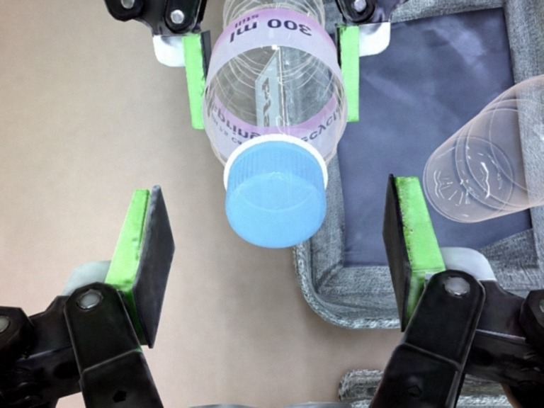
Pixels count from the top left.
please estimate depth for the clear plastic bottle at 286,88 The clear plastic bottle at 286,88 sits 17.5 cm from the camera.
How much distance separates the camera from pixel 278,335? The z-distance from the camera to pixel 278,335 is 47.7 cm.
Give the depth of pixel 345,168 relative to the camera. From the viewpoint of this photo, pixel 345,168 is 48.7 cm away.
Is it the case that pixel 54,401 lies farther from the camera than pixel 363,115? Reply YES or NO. NO
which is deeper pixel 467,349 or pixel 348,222 Comparing how far pixel 467,349 and pixel 348,222 are from the camera, the farther is pixel 348,222.
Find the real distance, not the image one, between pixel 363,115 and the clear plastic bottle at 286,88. The clear plastic bottle at 286,88 lies at a distance from pixel 363,115 of about 32.9 cm.
